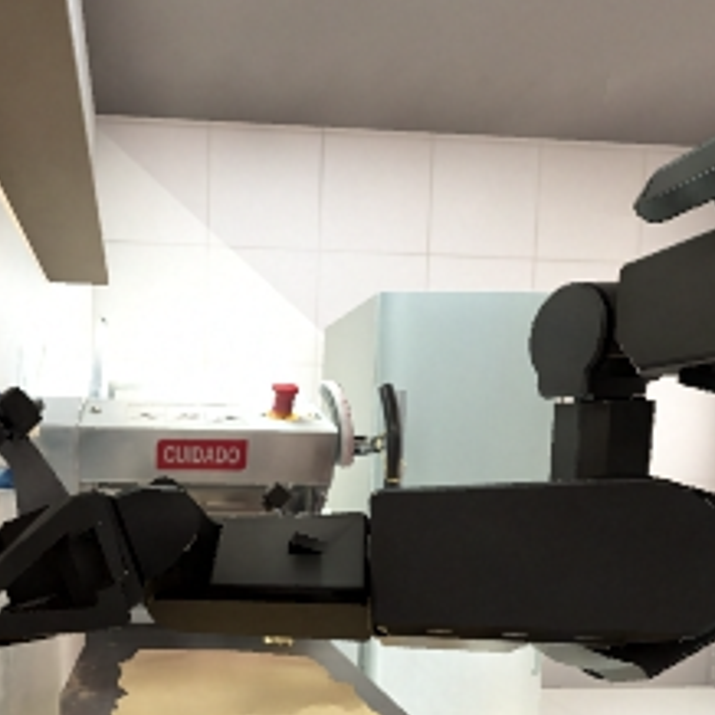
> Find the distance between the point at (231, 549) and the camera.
0.364 meters.
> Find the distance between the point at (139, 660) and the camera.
0.595 meters.
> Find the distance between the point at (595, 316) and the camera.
0.768 meters.
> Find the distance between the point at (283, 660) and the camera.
0.662 meters.
